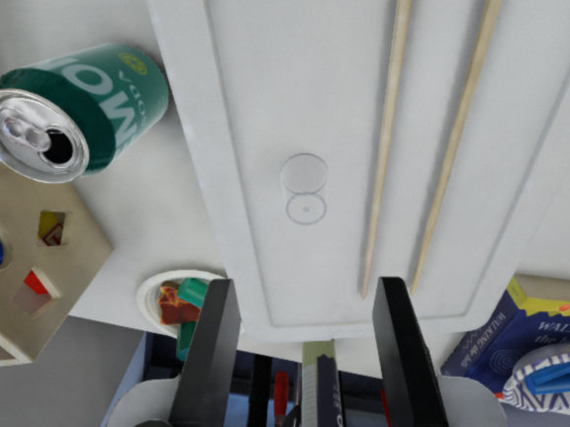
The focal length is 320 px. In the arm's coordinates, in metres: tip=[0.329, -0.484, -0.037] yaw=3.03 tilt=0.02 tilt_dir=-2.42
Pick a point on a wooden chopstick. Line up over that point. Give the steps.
Wooden chopstick: pixel (401, 12)
Where the gripper would land: (306, 199)
Gap right in the image ≈ 0.038 m
Gap up in the image ≈ 0.069 m
Image right, in the arm's axes = (cos(yaw), sin(yaw)) = (cos(3.03), sin(3.03)) = (-0.994, 0.111)
Image up, in the arm's axes = (-sin(yaw), cos(yaw)) = (-0.111, -0.994)
Move = gap right × image right + gap up × image up = 0.038 × (-0.994, 0.111) + 0.069 × (-0.111, -0.994) = (-0.045, -0.064) m
Goal = tip + move = (0.329, -0.484) + (-0.045, -0.064) = (0.284, -0.548) m
Distance to move = √((-0.045)² + (-0.064)²) = 0.078 m
Lined up already (within 0.02 m)? 0.078 ≥ 0.02, so no
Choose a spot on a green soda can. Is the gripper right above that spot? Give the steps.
Green soda can: pixel (76, 132)
Where the gripper would land: (306, 199)
Gap right in the image ≈ -0.121 m
Gap up in the image ≈ 0.014 m
Image right, in the arm's axes = (cos(yaw), sin(yaw)) = (cos(3.03), sin(3.03)) = (-0.994, 0.111)
Image up, in the arm's axes = (-sin(yaw), cos(yaw)) = (-0.111, -0.994)
Move = gap right × image right + gap up × image up = -0.121 × (-0.994, 0.111) + 0.014 × (-0.111, -0.994) = (0.119, -0.027) m
Goal = tip + move = (0.329, -0.484) + (0.119, -0.027) = (0.448, -0.511) m
Distance to move = √(0.119² + (-0.027)²) = 0.122 m
Lined up (within 0.02 m)? 0.122 ≥ 0.02, so no
